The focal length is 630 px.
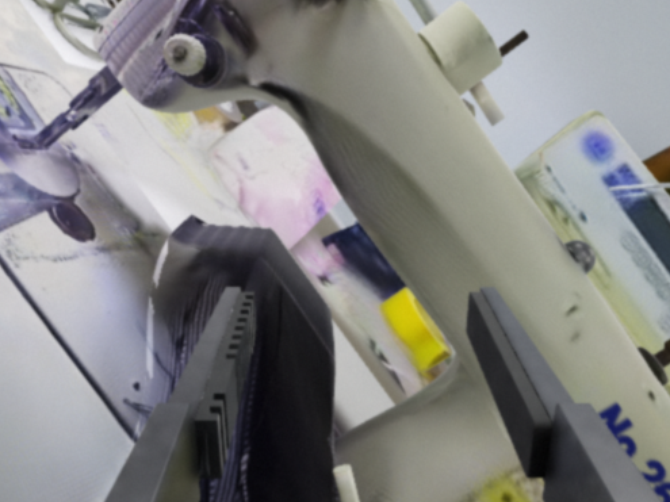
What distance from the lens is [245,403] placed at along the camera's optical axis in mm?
320

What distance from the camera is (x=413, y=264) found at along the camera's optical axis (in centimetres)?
33.2

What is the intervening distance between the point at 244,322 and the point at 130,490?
0.188ft

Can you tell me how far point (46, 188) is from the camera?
36.8 cm

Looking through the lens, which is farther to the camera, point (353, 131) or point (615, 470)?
point (353, 131)

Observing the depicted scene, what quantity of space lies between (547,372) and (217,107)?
1.814 ft

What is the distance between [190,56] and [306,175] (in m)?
0.36

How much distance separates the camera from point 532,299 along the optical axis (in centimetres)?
31.5

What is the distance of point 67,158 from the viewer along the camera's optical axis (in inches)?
16.10

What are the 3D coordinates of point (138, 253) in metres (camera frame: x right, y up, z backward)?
(-0.129, -0.002, -0.414)

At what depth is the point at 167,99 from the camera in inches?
13.61

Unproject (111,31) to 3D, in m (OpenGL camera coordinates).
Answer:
(-0.123, 0.120, -0.345)

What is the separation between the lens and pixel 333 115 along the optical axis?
1.050 feet

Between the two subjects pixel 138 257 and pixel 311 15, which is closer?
pixel 311 15

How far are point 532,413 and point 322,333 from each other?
1.161ft

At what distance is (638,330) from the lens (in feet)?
1.23

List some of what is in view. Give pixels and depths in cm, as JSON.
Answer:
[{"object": "black folded fabric", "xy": [290, 424], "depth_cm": 32.5}, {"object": "tension knob", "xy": [187, 52], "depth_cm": 29.6}, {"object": "cream stick", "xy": [347, 494], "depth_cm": 32.4}, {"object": "olive handled scissors", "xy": [62, 18], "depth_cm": 53.2}, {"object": "white cylinder", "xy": [460, 54], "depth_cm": 32.5}]

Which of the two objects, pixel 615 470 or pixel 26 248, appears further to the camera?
pixel 26 248
